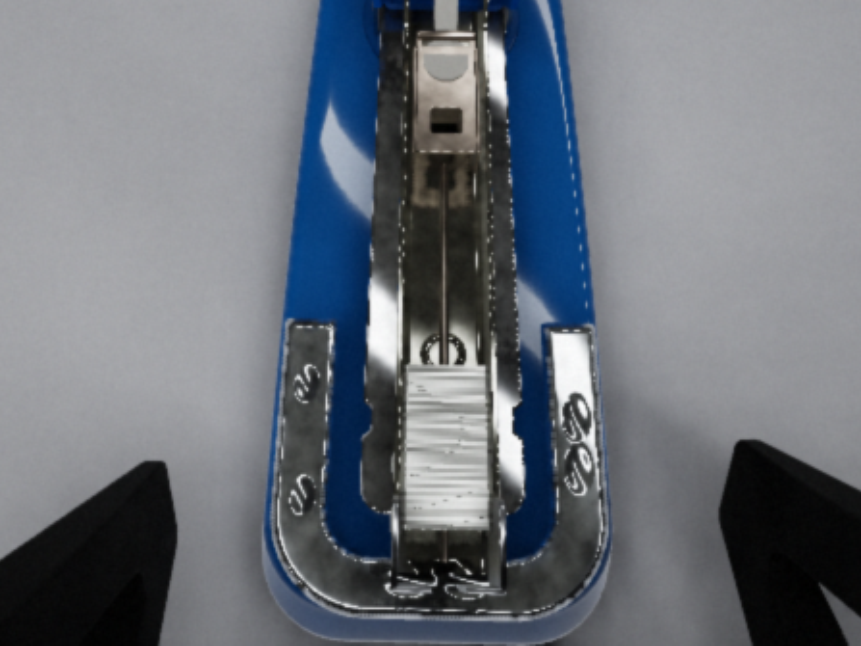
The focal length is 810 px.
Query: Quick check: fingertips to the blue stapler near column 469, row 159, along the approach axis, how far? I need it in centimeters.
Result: 4.9 cm.
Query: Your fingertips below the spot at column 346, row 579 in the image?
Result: No.
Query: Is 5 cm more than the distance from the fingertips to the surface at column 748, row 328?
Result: No.
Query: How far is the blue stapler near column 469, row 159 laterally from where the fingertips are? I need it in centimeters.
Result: 0.5 cm to the right or so.
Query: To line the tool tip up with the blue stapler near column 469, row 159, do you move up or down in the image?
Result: Camera frame says up.
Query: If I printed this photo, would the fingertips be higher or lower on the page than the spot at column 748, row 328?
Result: The fingertips are lower in the photo.
